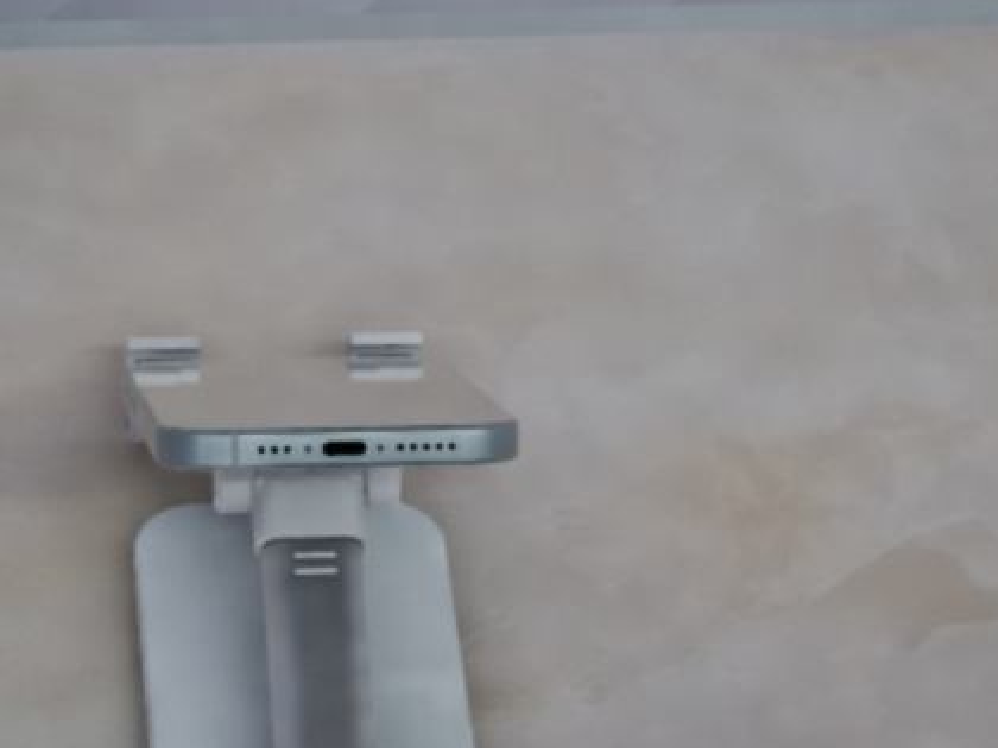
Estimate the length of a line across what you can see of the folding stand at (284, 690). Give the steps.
Real size ≈ 6.7 cm
Opposite edges: (145, 702), (462, 675)
Apparent size = √((462 - 145)² + (702 - 675)²) = 318 px
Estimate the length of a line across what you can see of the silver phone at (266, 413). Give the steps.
Real size ≈ 7.9 cm
Opposite edges: (131, 416), (503, 409)
Apparent size = √((503 - 131)² + (416 - 409)²) = 372 px
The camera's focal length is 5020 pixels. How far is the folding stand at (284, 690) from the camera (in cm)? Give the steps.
Distance from the camera = focal length · real size / apparent size = 5020 · 6.7 / 318 = 105.8 cm
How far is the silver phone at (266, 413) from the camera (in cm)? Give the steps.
Distance from the camera = focal length · real size / apparent size = 5020 · 7.9 / 372 = 106.6 cm
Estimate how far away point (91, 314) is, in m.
1.139
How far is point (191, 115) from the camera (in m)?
1.190
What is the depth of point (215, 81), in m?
1.199
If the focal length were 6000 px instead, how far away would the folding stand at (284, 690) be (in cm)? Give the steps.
Distance from the camera = focal length · real size / apparent size = 6000 · 6.7 / 318 = 126.4 cm
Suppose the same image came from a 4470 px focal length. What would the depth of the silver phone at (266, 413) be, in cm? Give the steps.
Distance from the camera = focal length · real size / apparent size = 4470 · 7.9 / 372 = 94.9 cm
